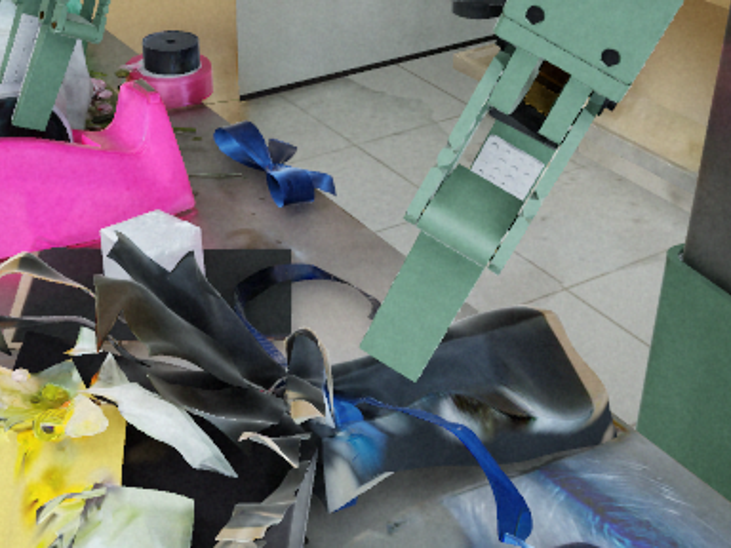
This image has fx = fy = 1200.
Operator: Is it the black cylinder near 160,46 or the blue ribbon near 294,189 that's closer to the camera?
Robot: the blue ribbon
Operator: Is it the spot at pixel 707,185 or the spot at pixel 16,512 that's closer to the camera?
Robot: the spot at pixel 16,512
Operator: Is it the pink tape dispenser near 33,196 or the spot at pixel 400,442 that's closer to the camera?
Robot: the spot at pixel 400,442
